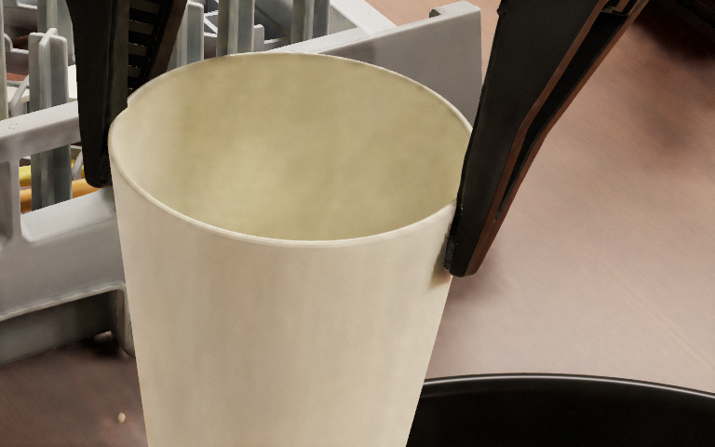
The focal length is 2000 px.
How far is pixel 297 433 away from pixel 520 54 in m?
0.09

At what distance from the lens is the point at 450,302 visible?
0.73 meters

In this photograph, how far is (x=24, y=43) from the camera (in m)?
0.86

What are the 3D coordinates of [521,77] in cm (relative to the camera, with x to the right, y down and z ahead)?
(3.1, -2.8, 37.8)

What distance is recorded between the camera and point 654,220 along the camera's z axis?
78.3 centimetres

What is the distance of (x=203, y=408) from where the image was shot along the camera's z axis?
0.41 meters

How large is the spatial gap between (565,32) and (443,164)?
0.07 metres

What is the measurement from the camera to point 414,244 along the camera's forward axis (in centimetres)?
38.8

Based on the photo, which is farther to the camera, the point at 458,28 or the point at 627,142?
the point at 627,142

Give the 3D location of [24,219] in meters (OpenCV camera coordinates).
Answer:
(-0.107, -0.001, 0.643)

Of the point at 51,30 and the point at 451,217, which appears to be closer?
the point at 451,217

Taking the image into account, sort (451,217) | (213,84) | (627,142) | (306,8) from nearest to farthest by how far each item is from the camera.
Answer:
(451,217)
(213,84)
(306,8)
(627,142)

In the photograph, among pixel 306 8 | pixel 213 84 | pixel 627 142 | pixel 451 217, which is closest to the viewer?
pixel 451 217

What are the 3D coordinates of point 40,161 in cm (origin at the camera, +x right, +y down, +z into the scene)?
(-11.2, -2.2, 70.4)

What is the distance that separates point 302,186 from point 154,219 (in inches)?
2.83

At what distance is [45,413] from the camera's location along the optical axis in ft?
2.18

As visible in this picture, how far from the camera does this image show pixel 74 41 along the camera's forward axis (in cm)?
40.4

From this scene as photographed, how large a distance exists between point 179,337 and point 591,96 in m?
0.48

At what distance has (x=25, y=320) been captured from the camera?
674 mm

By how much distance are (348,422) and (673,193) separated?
0.41m

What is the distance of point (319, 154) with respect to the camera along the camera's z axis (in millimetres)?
450

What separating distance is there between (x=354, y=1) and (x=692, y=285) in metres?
0.18

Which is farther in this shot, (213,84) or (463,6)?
(463,6)
